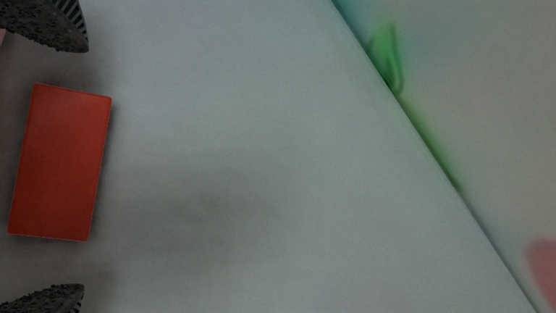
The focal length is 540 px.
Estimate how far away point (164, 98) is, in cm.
24.6
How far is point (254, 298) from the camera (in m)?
0.258
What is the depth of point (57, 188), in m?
0.215
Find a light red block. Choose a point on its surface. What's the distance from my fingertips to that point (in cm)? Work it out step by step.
Where the fingertips would meet: pixel (92, 168), depth ≈ 20.2 cm
Light red block: pixel (51, 179), depth ≈ 21.4 cm
Forward = object depth - fingertip depth = 21.4 - 20.2 = 1.2 cm
Right of the fingertips ≈ -2.0 cm
Down from the fingertips ≈ 0.5 cm
Total distance = √(forward² + right² + down²) = √(1.2² + (-2.0)² + 0.5²) = 2.4 cm
